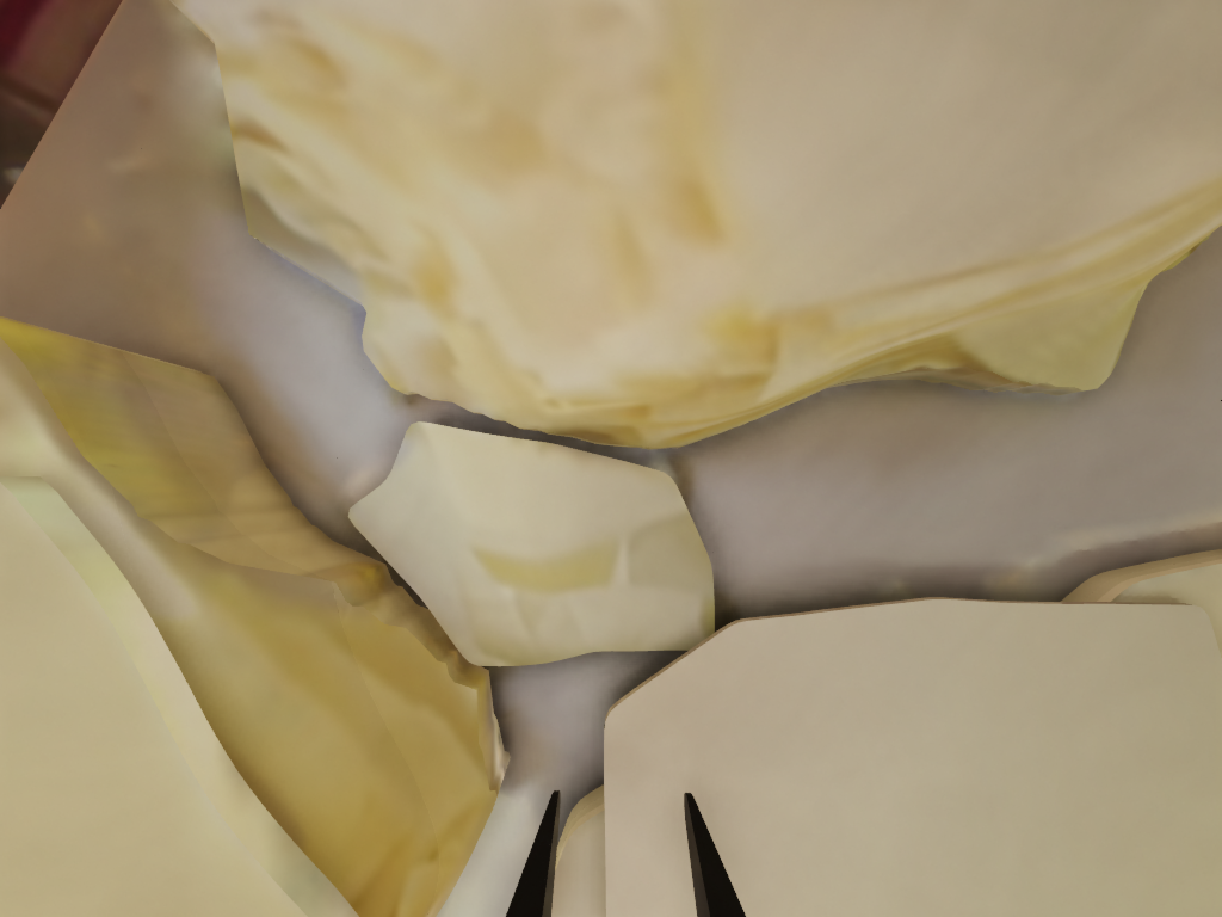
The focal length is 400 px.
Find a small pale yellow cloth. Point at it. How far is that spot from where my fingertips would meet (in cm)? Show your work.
Where the fingertips would meet: at (621, 793), depth: about 9.9 cm
Small pale yellow cloth: at (486, 528), depth: about 11.2 cm
Ahead = object depth - fingertip depth = 11.2 - 9.9 = 1.3 cm
Right of the fingertips: about -3.8 cm
Down from the fingertips: about -6.4 cm
Distance = sqrt(ahead^2 + right^2 + down^2) = sqrt(1.3^2 + (-3.8)^2 + (-6.4)^2) = 7.6 cm
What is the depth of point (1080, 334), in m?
0.106
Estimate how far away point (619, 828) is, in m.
0.105
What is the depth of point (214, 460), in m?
0.112
